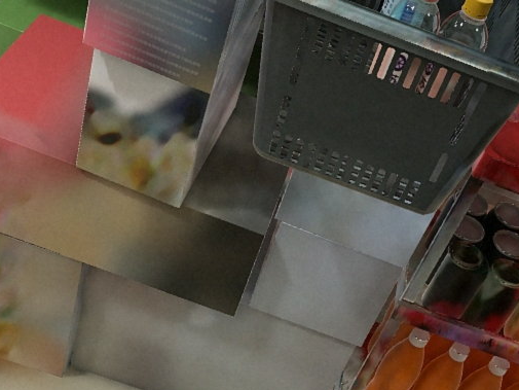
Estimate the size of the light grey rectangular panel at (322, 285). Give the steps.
True size: about 19.1 cm
Edges: (263, 263), (382, 307)
Size in pixels = sqrt((382 - 263)^2 + (307 - 263)^2) = 127 px
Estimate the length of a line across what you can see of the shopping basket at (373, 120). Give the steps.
True size: about 28.3 cm
Edges: (256, 107), (517, 107)
Size in pixels = 517 - 256 = 261 px
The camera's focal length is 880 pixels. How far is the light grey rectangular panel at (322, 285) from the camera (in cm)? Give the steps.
Distance from the camera = focal length * true size / size in pixels = 880 * 19.1 / 127 = 132.3 cm
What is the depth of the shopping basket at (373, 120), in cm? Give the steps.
Distance from the camera = focal length * true size / size in pixels = 880 * 28.3 / 261 = 95.4 cm
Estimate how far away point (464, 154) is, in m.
0.958
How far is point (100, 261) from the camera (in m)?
1.327
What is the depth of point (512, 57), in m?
1.024
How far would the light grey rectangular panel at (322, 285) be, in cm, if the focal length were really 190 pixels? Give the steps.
Distance from the camera = focal length * true size / size in pixels = 190 * 19.1 / 127 = 28.6 cm
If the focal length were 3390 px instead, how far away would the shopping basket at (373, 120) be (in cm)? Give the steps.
Distance from the camera = focal length * true size / size in pixels = 3390 * 28.3 / 261 = 367.6 cm
